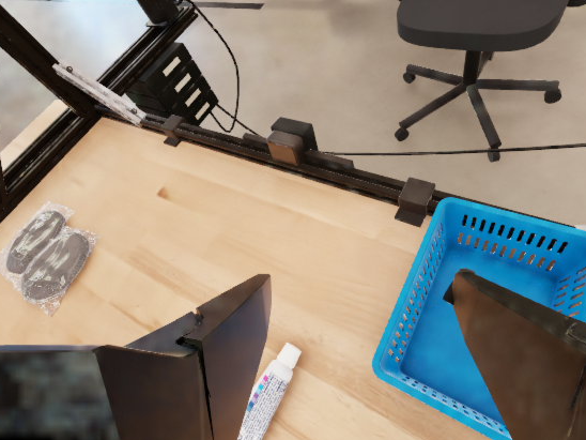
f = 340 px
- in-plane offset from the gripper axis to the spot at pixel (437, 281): 4 in right, then 4 in down
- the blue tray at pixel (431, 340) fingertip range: 8 in
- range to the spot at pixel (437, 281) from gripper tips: 9 in
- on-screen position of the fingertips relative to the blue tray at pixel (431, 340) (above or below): above
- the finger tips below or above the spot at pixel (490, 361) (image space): above
